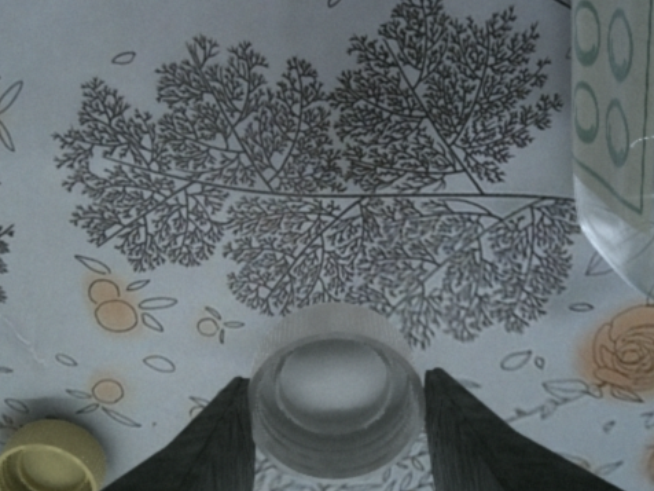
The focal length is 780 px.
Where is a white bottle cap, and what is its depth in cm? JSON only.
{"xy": [320, 422], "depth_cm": 15.2}
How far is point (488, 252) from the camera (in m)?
0.20
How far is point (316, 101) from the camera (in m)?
0.18
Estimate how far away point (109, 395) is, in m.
0.22
